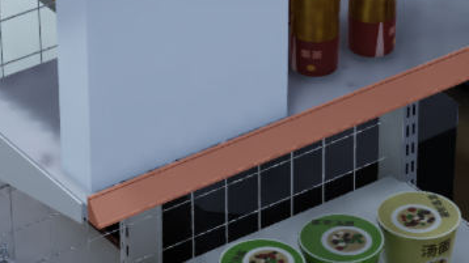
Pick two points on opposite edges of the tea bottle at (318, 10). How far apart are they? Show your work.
Physical size ≈ 6.3 cm
Edges: (290, 10), (340, 10)
Size in the image = 340 - 290 = 50 px
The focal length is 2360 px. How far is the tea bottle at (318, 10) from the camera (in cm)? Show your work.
Depth = focal length * physical size / size in the image = 2360 * 6.3 / 50 = 297.4 cm
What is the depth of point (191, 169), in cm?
288.0
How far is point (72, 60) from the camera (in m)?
2.78
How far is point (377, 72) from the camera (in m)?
3.07
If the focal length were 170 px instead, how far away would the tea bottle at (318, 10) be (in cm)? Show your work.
Depth = focal length * physical size / size in the image = 170 * 6.3 / 50 = 21.4 cm
